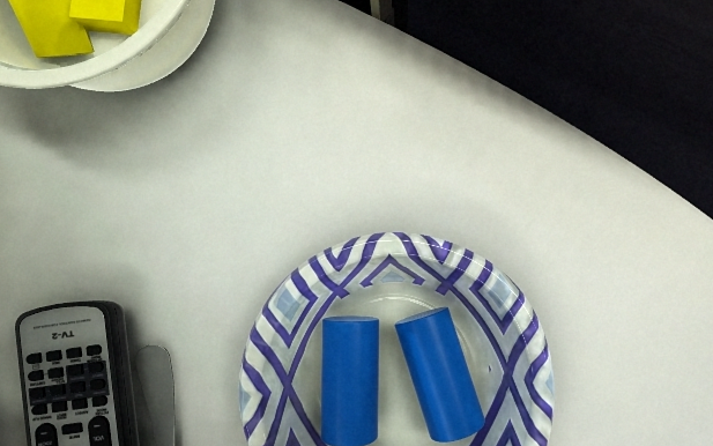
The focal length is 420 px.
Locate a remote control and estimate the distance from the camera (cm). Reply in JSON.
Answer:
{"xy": [78, 421], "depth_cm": 22.0}

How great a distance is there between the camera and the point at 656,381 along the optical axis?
210mm

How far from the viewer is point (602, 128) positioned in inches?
37.95

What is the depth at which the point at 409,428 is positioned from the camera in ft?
0.715

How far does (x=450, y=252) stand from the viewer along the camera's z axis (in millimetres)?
194

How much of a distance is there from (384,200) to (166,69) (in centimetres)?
13.6

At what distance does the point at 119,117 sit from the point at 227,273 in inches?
4.37

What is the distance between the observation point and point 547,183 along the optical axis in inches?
9.07

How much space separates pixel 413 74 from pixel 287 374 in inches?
7.10

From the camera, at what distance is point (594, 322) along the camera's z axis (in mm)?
218

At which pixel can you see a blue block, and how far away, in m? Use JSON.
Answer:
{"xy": [432, 371], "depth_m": 0.193}

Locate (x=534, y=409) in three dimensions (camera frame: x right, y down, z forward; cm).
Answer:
(8.4, 8.8, 18.2)

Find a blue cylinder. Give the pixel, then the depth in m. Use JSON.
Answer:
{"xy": [355, 424], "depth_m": 0.195}

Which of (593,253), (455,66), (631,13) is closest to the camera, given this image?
(593,253)

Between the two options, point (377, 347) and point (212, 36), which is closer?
point (377, 347)

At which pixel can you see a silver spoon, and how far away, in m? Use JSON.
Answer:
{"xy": [146, 361], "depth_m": 0.239}

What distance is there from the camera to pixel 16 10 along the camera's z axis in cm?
24.9

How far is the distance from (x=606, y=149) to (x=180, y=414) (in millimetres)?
283

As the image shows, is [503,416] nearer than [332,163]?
Yes

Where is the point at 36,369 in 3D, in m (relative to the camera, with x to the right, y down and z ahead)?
(-0.163, 0.077, 0.225)

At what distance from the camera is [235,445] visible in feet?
0.757
